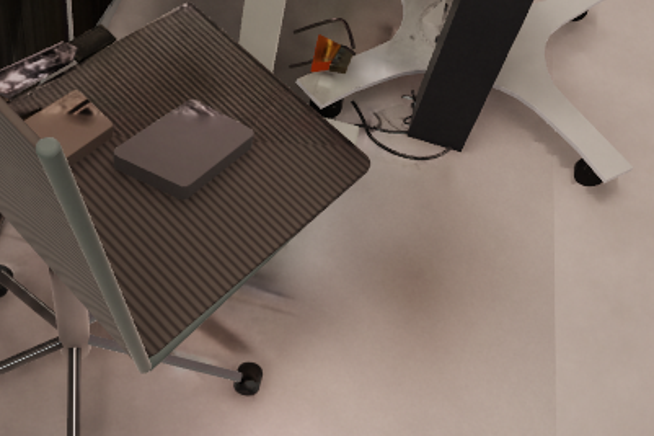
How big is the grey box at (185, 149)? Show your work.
True span ≈ 17.5 cm
Edges: (140, 180), (232, 119)
Span in the image = √((232 - 140)² + (180 - 119)²) = 110 px
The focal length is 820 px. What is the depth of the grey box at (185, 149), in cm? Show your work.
Distance from the camera = focal length · true span / span in the image = 820 · 17.5 / 110 = 130.5 cm
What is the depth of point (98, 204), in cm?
116.3
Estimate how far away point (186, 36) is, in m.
1.402
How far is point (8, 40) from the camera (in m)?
1.486
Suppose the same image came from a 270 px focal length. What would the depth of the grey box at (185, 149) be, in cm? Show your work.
Distance from the camera = focal length · true span / span in the image = 270 · 17.5 / 110 = 43.0 cm
